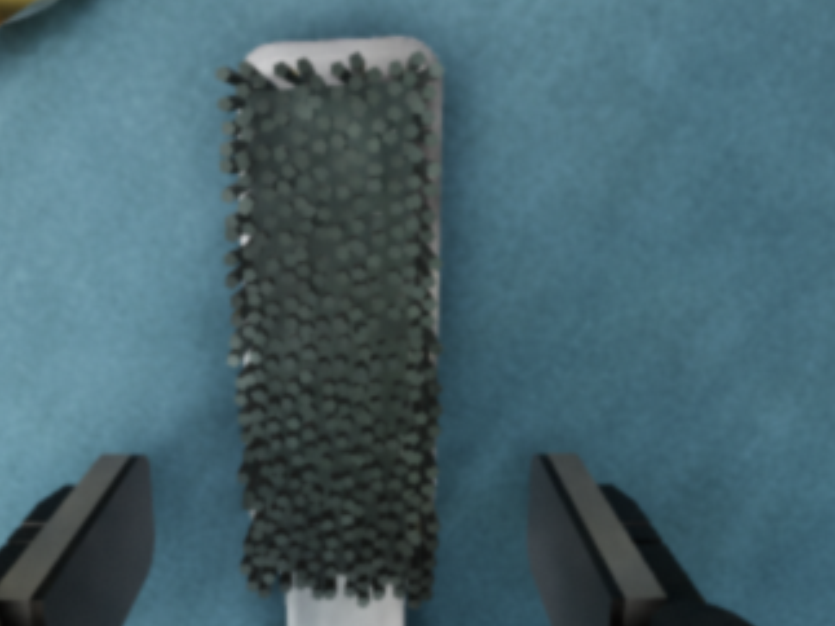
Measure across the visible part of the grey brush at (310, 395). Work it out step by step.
Physical size ≈ 3.1 cm
Opposite edges: (235, 399), (441, 389)
Size in pixels = √((441 − 235)² + (399 − 389)²) = 206 px
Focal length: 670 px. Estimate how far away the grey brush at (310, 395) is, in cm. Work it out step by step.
Distance = focal length × physical size / size in pixels = 670 × 3.1 / 206 = 10.1 cm
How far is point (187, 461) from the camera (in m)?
0.14
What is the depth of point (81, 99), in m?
0.12
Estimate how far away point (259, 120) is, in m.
0.10
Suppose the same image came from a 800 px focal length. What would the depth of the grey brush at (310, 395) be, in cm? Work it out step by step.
Distance = focal length × physical size / size in pixels = 800 × 3.1 / 206 = 12.0 cm
